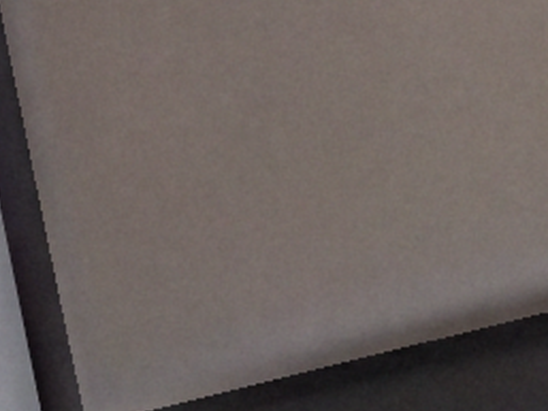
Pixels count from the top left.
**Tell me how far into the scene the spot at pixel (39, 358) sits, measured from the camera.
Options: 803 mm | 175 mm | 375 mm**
175 mm

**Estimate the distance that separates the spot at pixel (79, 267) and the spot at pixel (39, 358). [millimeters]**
13 mm

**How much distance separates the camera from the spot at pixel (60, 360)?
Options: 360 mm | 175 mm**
175 mm

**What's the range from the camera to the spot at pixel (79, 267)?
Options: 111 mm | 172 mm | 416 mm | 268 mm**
172 mm

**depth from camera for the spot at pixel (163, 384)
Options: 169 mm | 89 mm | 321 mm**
169 mm

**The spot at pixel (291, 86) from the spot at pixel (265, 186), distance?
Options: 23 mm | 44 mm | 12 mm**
12 mm

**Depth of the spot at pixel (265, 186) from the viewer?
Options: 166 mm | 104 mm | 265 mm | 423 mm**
166 mm

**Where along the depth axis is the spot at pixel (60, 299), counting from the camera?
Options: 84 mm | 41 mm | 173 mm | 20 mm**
173 mm

